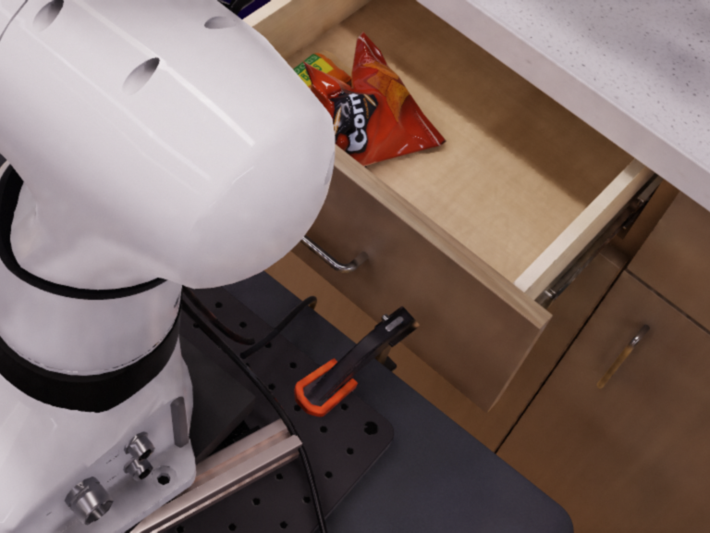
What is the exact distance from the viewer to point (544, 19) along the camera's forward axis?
101.6 cm

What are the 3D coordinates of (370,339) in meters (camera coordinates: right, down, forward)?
(0.011, 0.054, 0.838)

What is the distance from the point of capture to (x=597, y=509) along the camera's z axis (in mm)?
1413

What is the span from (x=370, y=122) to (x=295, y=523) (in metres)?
0.413

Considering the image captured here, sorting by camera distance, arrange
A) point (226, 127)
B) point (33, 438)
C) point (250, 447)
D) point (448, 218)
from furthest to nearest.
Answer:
1. point (448, 218)
2. point (250, 447)
3. point (33, 438)
4. point (226, 127)

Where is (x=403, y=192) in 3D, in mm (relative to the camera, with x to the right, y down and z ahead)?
(47, -71, 1072)

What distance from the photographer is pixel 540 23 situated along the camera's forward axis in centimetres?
101.2

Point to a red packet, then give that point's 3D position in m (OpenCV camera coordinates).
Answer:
(384,129), at (0.028, -0.130, 1.059)

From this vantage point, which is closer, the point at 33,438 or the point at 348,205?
the point at 33,438

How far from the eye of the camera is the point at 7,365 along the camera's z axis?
2.053 feet

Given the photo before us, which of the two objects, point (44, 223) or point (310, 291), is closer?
point (44, 223)

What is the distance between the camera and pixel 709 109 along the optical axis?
3.247 ft

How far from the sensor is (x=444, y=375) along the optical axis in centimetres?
101.6

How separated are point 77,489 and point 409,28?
2.291 ft

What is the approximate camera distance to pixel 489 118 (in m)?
1.146

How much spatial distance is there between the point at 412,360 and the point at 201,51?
1093mm

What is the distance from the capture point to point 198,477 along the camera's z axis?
2.494 ft

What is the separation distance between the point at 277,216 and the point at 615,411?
916mm
